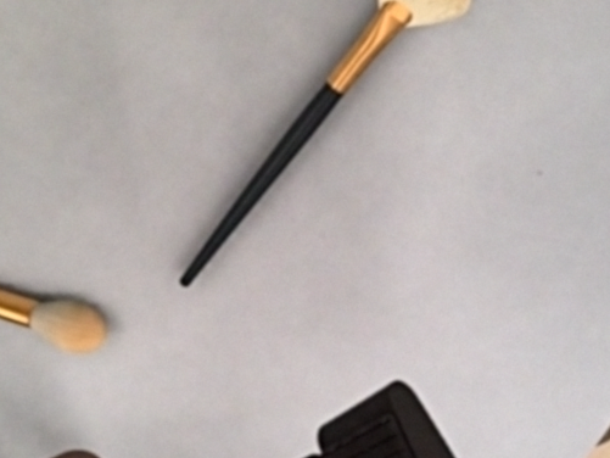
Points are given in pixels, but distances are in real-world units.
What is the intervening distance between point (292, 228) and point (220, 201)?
0.098 ft

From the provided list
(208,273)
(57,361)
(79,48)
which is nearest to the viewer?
(79,48)

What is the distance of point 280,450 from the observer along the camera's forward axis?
302 mm

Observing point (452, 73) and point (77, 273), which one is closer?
point (452, 73)

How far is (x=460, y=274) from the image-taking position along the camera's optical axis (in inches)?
8.65

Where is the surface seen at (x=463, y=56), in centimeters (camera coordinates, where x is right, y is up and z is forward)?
(5.3, 5.8, 16.8)

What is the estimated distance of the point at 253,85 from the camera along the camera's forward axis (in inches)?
7.01

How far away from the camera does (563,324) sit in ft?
0.764

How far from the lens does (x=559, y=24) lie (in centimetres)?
15.9

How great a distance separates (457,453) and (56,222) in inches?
10.17

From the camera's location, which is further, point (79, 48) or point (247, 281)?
point (247, 281)

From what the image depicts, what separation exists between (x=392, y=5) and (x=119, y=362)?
0.217 meters

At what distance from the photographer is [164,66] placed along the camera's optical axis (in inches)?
6.87

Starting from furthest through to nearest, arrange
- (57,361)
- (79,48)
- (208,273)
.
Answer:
(57,361) → (208,273) → (79,48)

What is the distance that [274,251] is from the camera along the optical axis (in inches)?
8.57

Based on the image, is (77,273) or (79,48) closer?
(79,48)

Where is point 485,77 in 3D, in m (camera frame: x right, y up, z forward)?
(0.062, 0.052, 0.172)

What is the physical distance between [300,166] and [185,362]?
126 mm

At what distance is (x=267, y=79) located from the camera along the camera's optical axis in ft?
0.580

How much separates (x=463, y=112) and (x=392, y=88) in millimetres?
26

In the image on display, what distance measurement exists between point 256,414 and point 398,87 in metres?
0.193

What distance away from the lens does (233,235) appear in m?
0.214

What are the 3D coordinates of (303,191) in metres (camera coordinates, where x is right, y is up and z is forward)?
(0.000, 0.014, 0.201)
